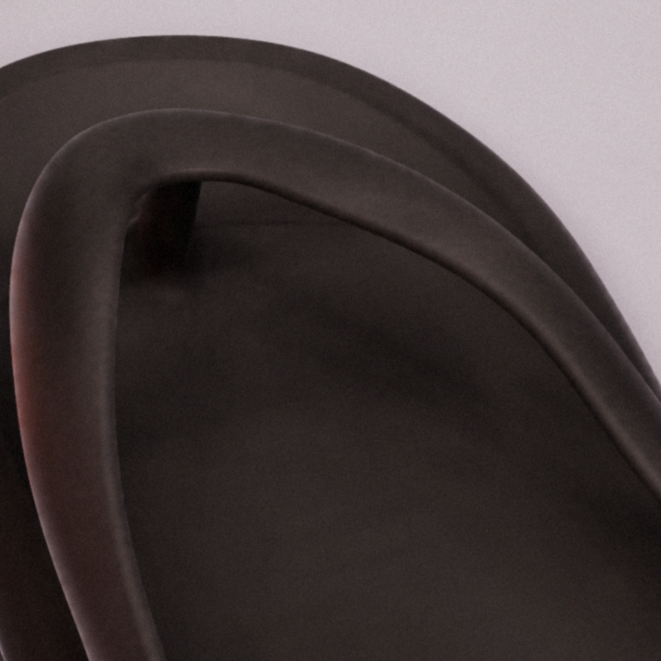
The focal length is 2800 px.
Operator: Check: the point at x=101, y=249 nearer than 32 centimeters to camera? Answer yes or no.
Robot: No
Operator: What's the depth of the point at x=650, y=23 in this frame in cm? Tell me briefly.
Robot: About 54 centimeters from the camera.
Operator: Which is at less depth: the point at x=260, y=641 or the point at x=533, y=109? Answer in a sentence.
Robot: The nearer one is the point at x=260, y=641.
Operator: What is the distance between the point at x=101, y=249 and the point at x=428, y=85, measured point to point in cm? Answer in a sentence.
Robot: It comes to 14 centimeters.
